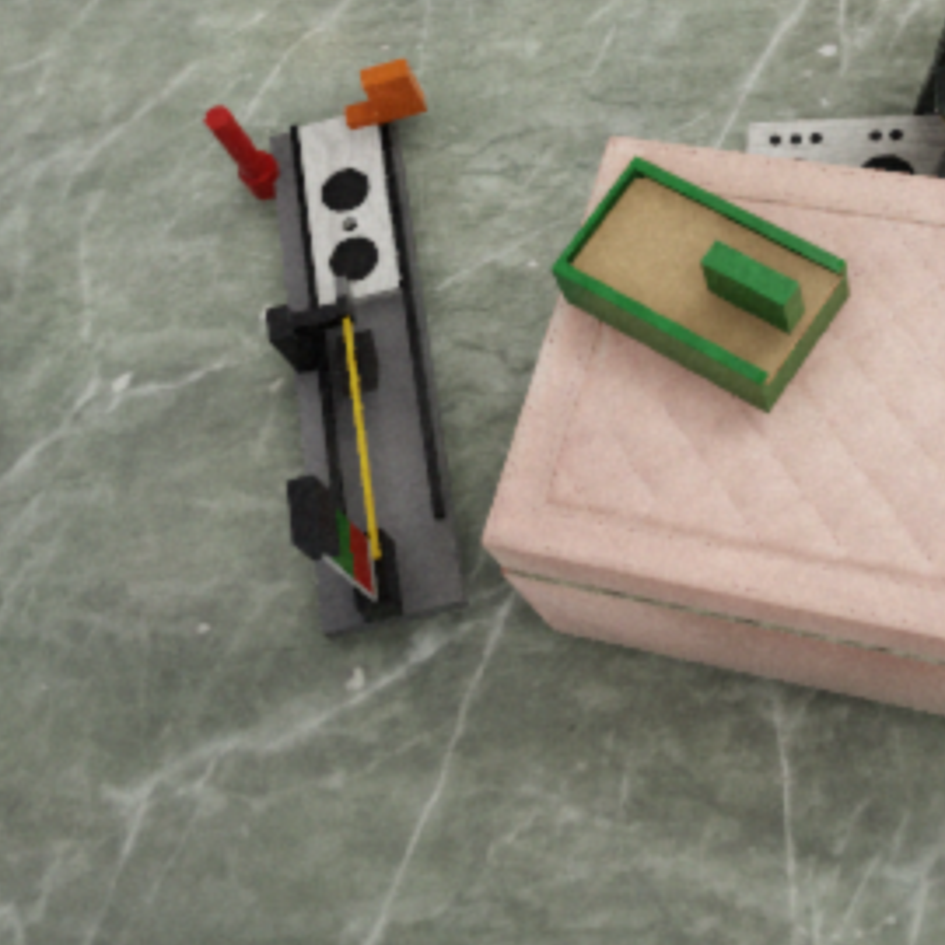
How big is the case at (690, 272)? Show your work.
Actual size ≈ 9.3 cm
Endpoints: (591, 217), (816, 342)
Size in pixels = sqrt((816 - 591)^2 + (342 - 217)^2) = 257 px
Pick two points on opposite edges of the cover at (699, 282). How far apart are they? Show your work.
Actual size ≈ 4.2 cm
Endpoints: (676, 321), (735, 224)
Size in pixels = sqrt((735 - 676)^2 + (321 - 224)^2) = 114 px
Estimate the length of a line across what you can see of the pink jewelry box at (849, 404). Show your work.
Actual size ≈ 19.4 cm
Endpoints: (804, 685), (887, 171)
Size in pixels = sqrt((887 - 804)^2 + (685 - 171)^2) = 521 px
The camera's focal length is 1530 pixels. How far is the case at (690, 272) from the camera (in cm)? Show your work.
Depth = focal length * actual size / size in pixels = 1530 * 9.3 / 257 = 55.4 cm
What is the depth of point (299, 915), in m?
0.611
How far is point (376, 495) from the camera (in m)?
0.660
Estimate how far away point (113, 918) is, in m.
0.624
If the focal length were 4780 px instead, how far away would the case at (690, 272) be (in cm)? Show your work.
Depth = focal length * actual size / size in pixels = 4780 * 9.3 / 257 = 173.0 cm
